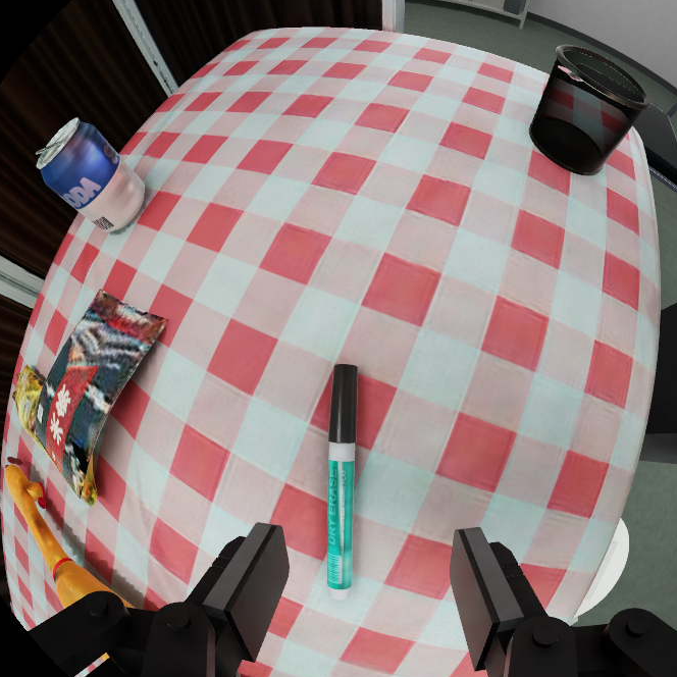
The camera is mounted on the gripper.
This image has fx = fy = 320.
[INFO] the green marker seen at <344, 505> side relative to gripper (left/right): Left.
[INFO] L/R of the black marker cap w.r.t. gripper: Left.
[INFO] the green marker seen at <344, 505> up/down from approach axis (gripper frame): Down: 3 centimetres.
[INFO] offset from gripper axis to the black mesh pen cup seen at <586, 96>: Right: 16 centimetres / up: 24 centimetres.
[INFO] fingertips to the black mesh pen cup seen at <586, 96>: 30 centimetres.
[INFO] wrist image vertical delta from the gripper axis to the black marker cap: Up: 3 centimetres.
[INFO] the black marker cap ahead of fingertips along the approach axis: 10 centimetres.
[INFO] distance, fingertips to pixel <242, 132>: 35 centimetres.
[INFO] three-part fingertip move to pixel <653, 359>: Right: 22 centimetres / up: 4 centimetres / forward: 12 centimetres.
